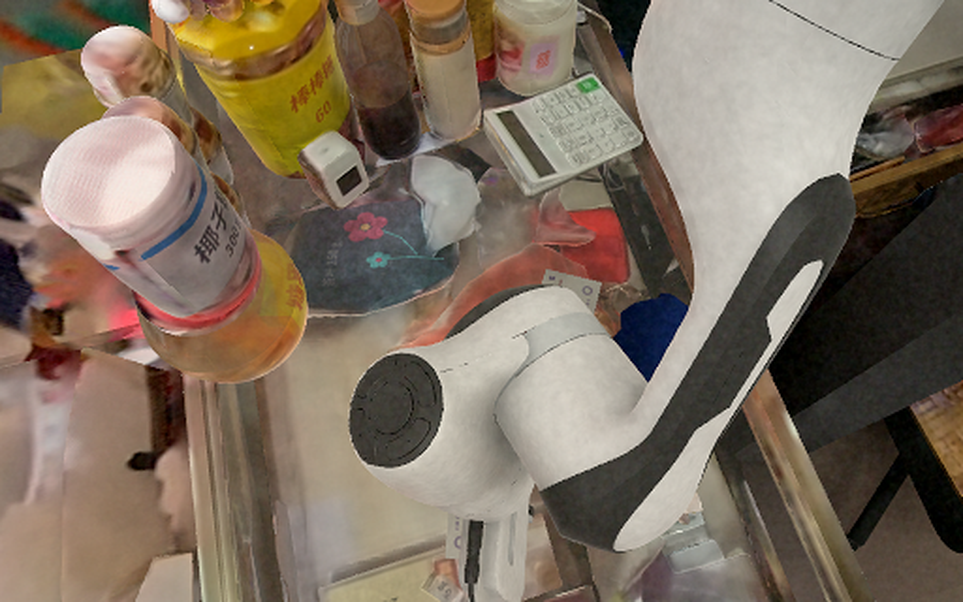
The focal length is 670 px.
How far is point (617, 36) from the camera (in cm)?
101.6
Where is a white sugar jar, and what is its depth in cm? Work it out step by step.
Position in the image: (518, 47)
Endpoints: (495, 47), (573, 47)
Apparent size = 573 - 495 = 78 px
Physical size: about 9.3 cm
Distance from the camera = focal length * physical size / apparent size = 670 * 9.3 / 78 = 79.9 cm
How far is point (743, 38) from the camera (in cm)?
27.4
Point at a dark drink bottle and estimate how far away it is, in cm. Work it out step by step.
Position in the image: (388, 81)
Endpoints: (350, 91), (407, 78)
Apparent size = sqrt((407 - 350)^2 + (91 - 78)^2) = 58 px
Physical size: about 6.3 cm
Distance from the camera = focal length * physical size / apparent size = 670 * 6.3 / 58 = 72.8 cm
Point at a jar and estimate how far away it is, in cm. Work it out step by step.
Position in the image: (196, 254)
Endpoints: (136, 291), (236, 213)
Apparent size = sqrt((236 - 136)^2 + (291 - 213)^2) = 127 px
Physical size: about 9.7 cm
Distance from the camera = focal length * physical size / apparent size = 670 * 9.7 / 127 = 51.2 cm
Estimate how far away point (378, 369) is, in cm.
41.1
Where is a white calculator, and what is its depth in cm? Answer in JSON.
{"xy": [599, 128], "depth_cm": 80.4}
